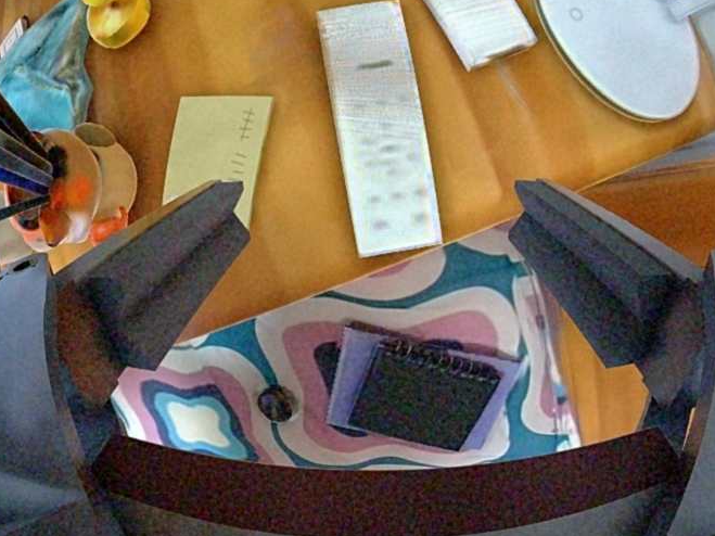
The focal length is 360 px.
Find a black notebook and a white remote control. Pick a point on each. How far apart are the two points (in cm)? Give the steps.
Black notebook: pixel (430, 397), depth ≈ 39.4 cm
White remote control: pixel (390, 127), depth ≈ 17.0 cm
Difference in the image plane ≈ 24.4 cm
Depth difference = 39.4 − 17.0 = 22.4 cm
Total distance = √(difference in the image plane² + depth difference²) = √(24.4² + 22.4²) = 33.1 cm
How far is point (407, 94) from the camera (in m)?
0.168
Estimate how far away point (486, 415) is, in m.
0.405
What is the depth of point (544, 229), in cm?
9.1
